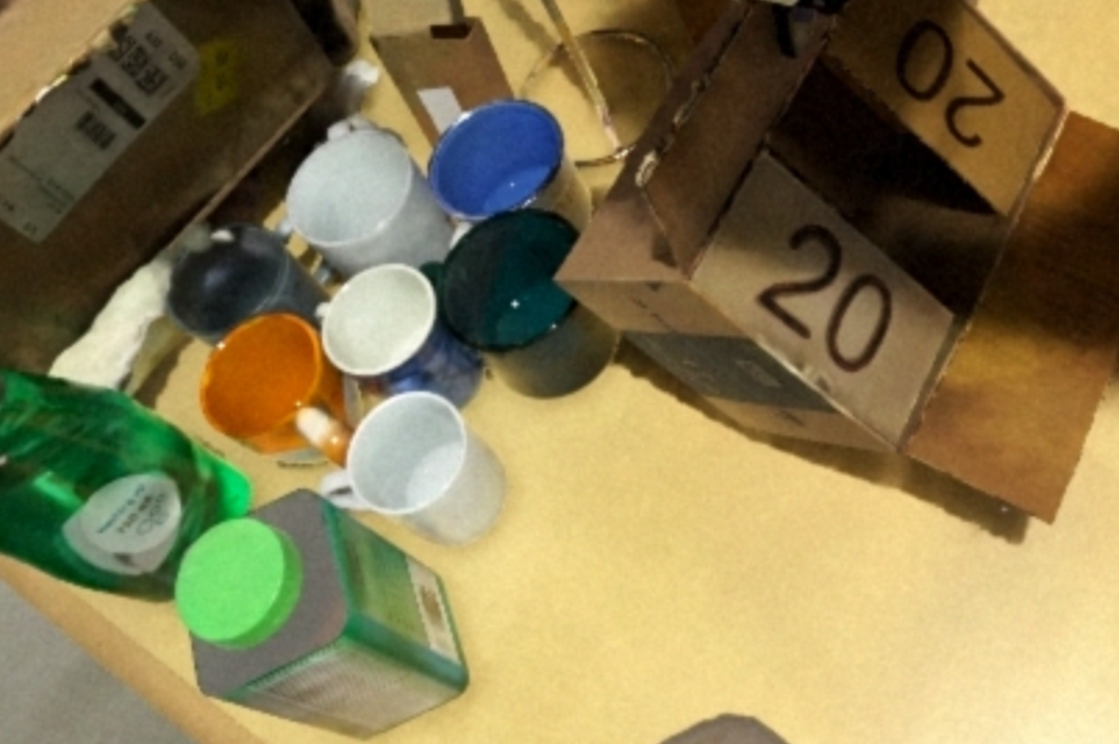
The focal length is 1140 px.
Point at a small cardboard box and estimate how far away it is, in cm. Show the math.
Location: (420, 12)
Opposite edges: (386, 71), (479, 17)
Apparent size = √((479 - 386)² + (71 - 17)²) = 108 px
Actual size ≈ 8.1 cm
Depth = focal length · actual size / apparent size = 1140 · 8.1 / 108 = 85.5 cm
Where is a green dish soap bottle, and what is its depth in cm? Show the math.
Location: (137, 487)
Opposite edges: (23, 563), (97, 385)
Apparent size = √((97 - 23)² + (563 - 385)²) = 193 px
Actual size ≈ 10.9 cm
Depth = focal length · actual size / apparent size = 1140 · 10.9 / 193 = 64.4 cm
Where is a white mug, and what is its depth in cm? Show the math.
Location: (437, 481)
Opposite edges: (358, 430), (493, 524)
Apparent size = √((493 - 358)² + (524 - 430)²) = 165 px
Actual size ≈ 10.5 cm
Depth = focal length · actual size / apparent size = 1140 · 10.5 / 165 = 72.5 cm
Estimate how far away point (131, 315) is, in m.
0.766
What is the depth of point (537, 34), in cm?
95.5
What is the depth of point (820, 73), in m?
0.732
